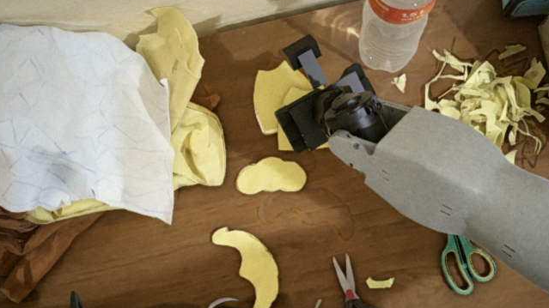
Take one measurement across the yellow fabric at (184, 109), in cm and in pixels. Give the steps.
Real span ≈ 26.7 cm
Endpoints: (156, 7), (205, 185)
Apparent span = √((205 − 156)² + (185 − 7)²) = 185 px
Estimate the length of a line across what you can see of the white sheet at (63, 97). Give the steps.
Real span ≈ 25.0 cm
Endpoints: (55, 210), (69, 30)
Apparent span = √((69 − 55)² + (210 − 30)²) = 181 px
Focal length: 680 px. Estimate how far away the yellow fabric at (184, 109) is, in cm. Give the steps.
Distance = focal length × real span / apparent span = 680 × 26.7 / 185 = 98.1 cm
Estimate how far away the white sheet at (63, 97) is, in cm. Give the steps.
Distance = focal length × real span / apparent span = 680 × 25.0 / 181 = 93.9 cm
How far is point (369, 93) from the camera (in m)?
0.78
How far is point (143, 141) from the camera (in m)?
0.97
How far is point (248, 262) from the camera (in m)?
1.00
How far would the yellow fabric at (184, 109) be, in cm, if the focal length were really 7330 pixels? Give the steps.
Distance = focal length × real span / apparent span = 7330 × 26.7 / 185 = 1057.9 cm
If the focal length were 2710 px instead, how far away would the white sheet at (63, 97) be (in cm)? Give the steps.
Distance = focal length × real span / apparent span = 2710 × 25.0 / 181 = 374.3 cm
